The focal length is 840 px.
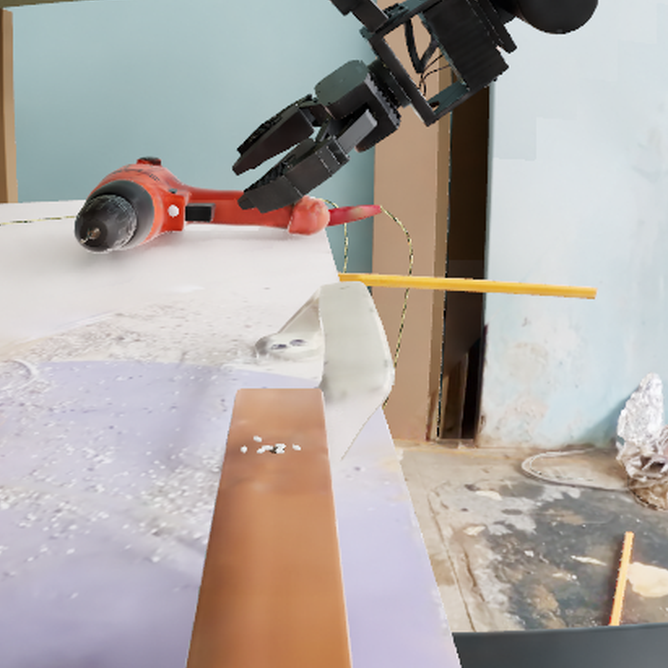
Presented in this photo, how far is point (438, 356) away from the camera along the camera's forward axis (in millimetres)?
1702

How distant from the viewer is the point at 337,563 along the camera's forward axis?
10.6cm

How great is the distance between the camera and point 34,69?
67.91 inches

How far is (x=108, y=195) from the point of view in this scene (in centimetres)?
61.1

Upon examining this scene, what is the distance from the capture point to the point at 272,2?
64.71 inches
